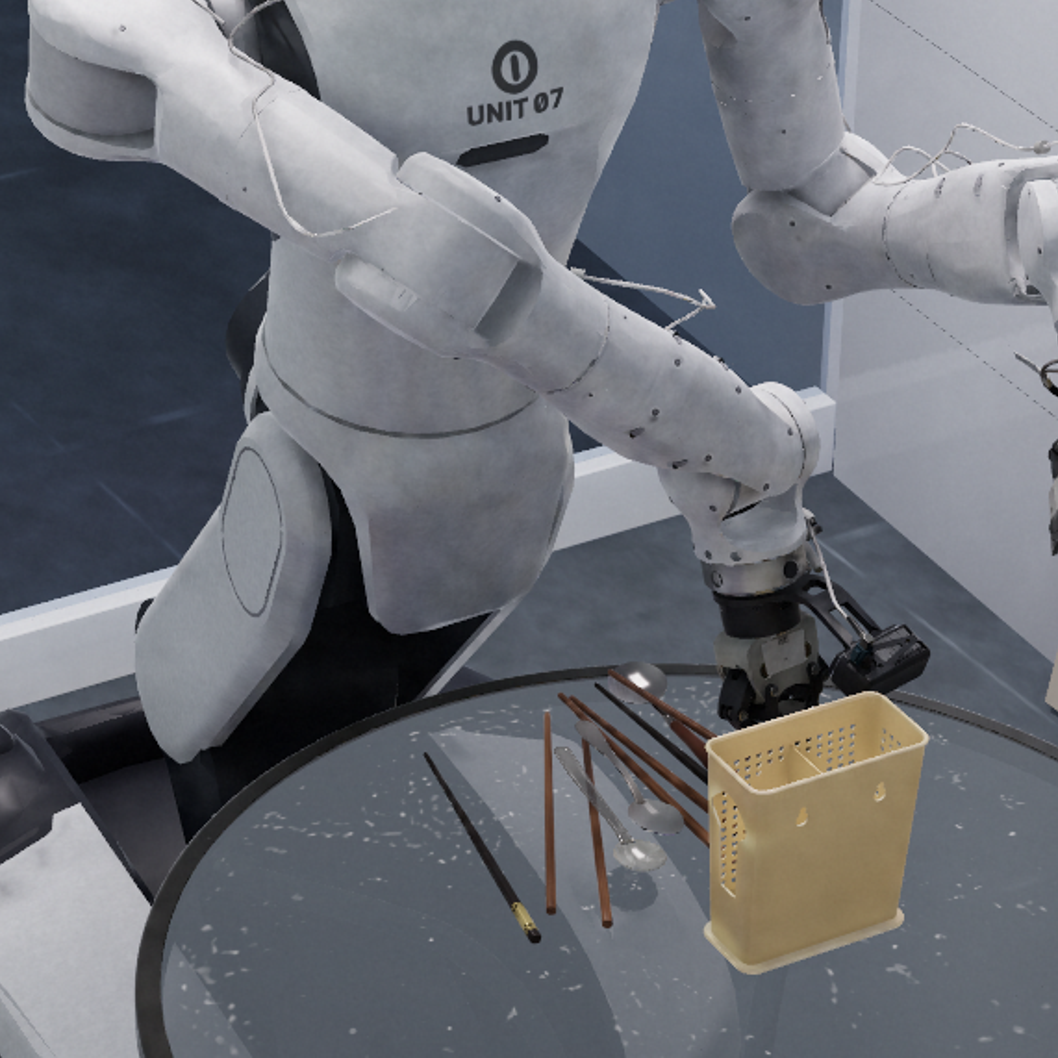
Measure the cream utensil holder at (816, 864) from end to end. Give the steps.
Actual size ≈ 17.5 cm
Opposite edges: (814, 955), (817, 706)
Size in the image = √((817 − 814)² + (955 − 706)²) = 249 px
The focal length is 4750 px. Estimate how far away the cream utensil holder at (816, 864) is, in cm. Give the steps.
Depth = focal length × actual size ÷ size in the image = 4750 × 17.5 ÷ 249 = 333.8 cm
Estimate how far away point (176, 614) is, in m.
3.856
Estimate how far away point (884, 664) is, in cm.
335.0
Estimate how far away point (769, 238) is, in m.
3.612
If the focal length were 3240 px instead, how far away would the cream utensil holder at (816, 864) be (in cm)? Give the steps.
Depth = focal length × actual size ÷ size in the image = 3240 × 17.5 ÷ 249 = 227.7 cm
